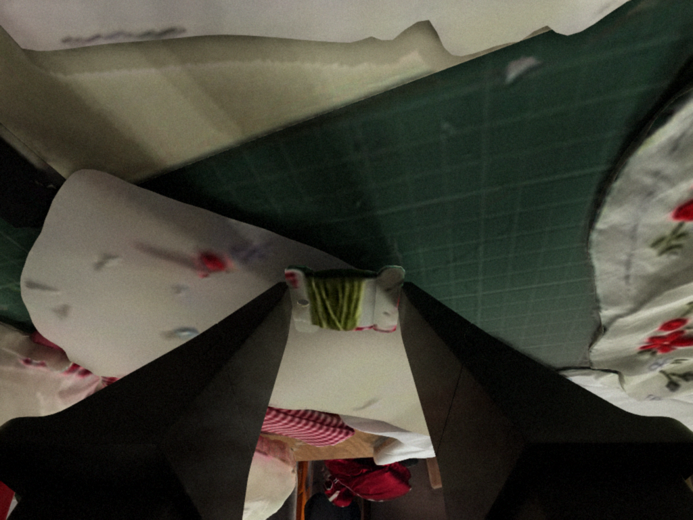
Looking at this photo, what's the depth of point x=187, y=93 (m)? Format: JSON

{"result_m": 0.075}

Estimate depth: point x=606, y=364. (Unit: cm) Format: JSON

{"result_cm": 17.6}

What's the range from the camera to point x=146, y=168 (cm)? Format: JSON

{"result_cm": 9.0}

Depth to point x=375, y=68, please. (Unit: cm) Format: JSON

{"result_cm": 7.1}

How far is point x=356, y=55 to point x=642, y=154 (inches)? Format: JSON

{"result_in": 2.9}

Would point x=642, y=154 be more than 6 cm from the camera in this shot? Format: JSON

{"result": true}

